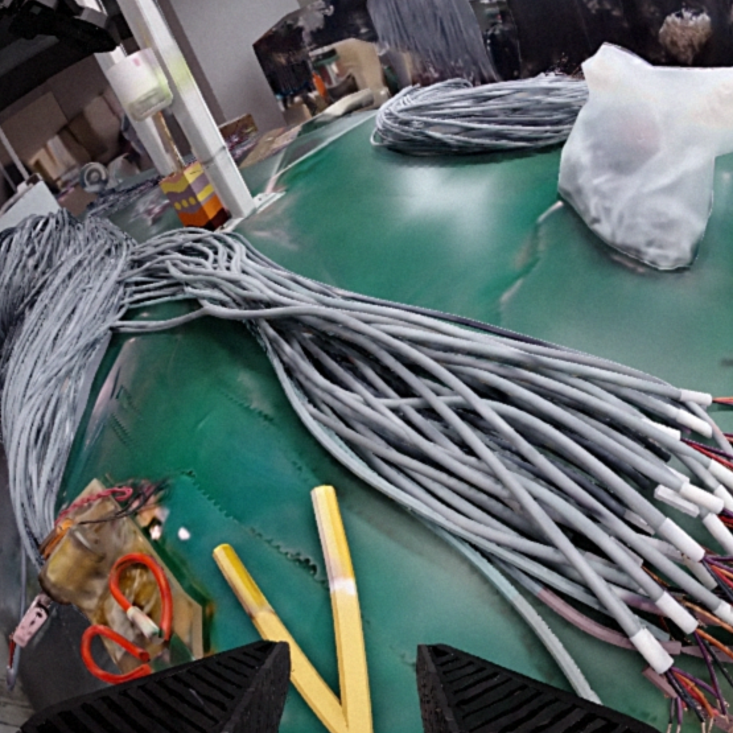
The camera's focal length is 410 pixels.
Input: Please report the distance between the lens and the piled grey cables located at (3, 295). Report lengths in centimetres.
Output: 45.8 cm.
Input: Compute the depth of the white bag located at (634, 135) in camera coordinates. Report lengths in centimetres.
Output: 26.9 cm.
Input: What is the depth value of point (354, 437)? Report lengths in centimetres.
Output: 24.9 cm.
Input: the mauve cable located at (628, 643) or point (682, 484) nearer to camera
Output: The mauve cable located at (628, 643).
Input: distance camera point (143, 732)
Report lengths in centimetres.
Output: 3.4 cm.
Input: If I drew a straight line from the piled grey cables located at (3, 295) to the white bag located at (634, 135), how long would it be? Report lengths in centimetres.
Output: 84.0 cm.
Input: From the viewpoint of this shot, is point (484, 152) under 30 cm away? (Y/N)
Output: N.
Input: is point (348, 727) closer than 8 cm to the camera
(Y/N)
Output: N.
